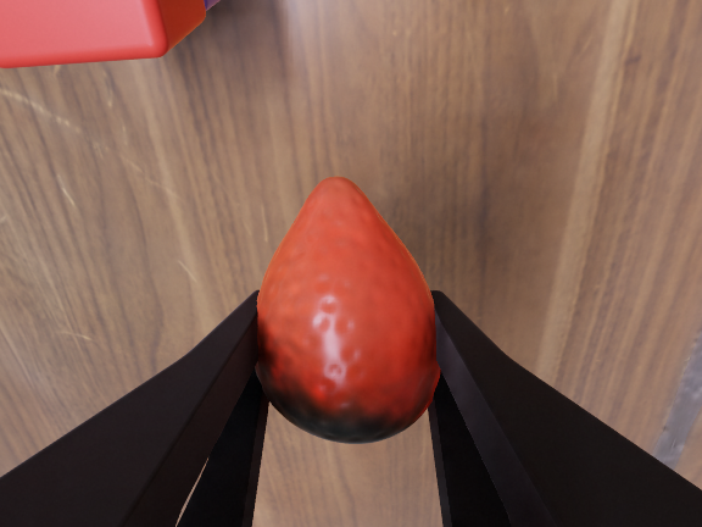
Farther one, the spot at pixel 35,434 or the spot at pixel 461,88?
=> The spot at pixel 35,434
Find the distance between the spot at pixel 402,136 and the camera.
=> 21.4 centimeters
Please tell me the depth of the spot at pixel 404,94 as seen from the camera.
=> 20.5 centimeters
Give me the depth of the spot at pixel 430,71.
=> 20.0 centimeters
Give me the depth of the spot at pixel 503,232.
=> 24.0 centimeters
